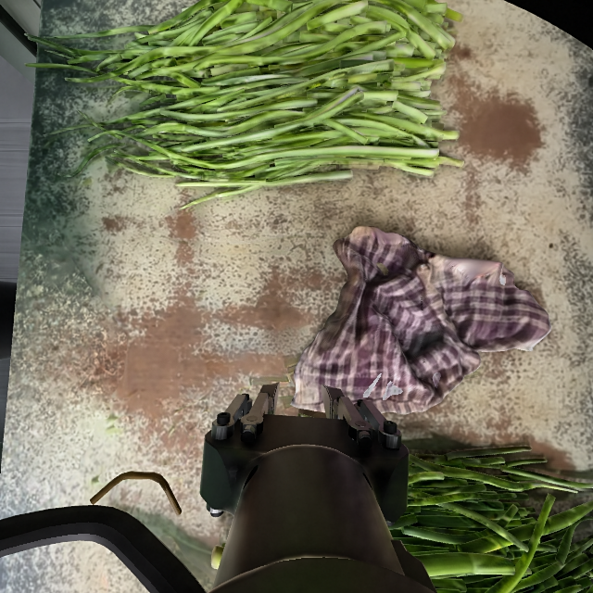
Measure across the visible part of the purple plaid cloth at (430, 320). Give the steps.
Real span ≈ 15.8 cm
Opposite edges: (404, 414), (448, 256)
Span in the image = √((448 - 404)² + (414 - 256)²) = 164 px
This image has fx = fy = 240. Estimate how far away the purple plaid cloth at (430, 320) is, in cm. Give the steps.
Depth = focal length × real span / span in the image = 240 × 15.8 / 164 = 23.1 cm
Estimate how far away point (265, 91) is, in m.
0.226
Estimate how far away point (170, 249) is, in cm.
24.3
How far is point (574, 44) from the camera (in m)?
0.260
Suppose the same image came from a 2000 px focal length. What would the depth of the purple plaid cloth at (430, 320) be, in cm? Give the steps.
Depth = focal length × real span / span in the image = 2000 × 15.8 / 164 = 192.7 cm
